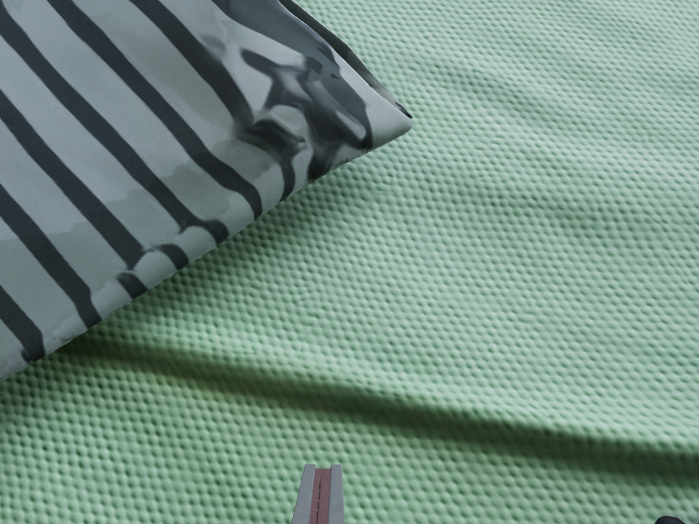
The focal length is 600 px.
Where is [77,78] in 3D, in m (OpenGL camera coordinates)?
(-0.146, 0.099, -0.325)

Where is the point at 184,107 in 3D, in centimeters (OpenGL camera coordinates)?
(-9.0, 8.4, -32.9)

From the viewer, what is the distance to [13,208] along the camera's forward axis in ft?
1.021

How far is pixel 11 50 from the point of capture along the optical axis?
0.320 metres

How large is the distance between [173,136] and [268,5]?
95 millimetres

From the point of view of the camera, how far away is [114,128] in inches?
12.77

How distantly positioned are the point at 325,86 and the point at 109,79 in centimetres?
11.7

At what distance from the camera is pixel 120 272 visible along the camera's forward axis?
12.69 inches

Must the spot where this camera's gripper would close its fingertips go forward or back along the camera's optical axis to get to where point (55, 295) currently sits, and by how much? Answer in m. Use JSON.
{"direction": "forward", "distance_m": 0.113}

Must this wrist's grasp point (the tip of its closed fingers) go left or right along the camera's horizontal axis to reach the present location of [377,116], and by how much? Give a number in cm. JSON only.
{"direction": "right", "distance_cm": 2.5}

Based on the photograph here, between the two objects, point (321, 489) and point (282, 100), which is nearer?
point (321, 489)

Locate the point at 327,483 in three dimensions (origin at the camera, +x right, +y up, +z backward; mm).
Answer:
(-7, -70, -190)

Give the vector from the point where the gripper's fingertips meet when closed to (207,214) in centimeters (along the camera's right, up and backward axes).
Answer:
(-6.9, 10.4, -13.1)

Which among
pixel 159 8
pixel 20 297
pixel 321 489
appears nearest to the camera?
pixel 321 489

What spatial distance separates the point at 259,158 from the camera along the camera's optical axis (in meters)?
0.335

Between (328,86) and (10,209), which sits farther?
(328,86)

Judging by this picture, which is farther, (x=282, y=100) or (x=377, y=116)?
(x=377, y=116)

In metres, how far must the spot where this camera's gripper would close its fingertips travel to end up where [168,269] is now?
0.176

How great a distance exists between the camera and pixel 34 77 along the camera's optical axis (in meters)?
0.320

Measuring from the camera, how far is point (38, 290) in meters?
0.313

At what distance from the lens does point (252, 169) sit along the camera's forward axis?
33.6cm

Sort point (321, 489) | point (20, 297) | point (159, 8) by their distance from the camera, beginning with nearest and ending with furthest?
1. point (321, 489)
2. point (20, 297)
3. point (159, 8)

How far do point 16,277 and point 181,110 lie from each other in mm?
122

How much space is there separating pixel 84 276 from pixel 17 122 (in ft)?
0.285

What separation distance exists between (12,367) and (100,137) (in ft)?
0.419

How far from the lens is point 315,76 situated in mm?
341

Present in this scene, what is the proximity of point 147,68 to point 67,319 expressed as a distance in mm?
142
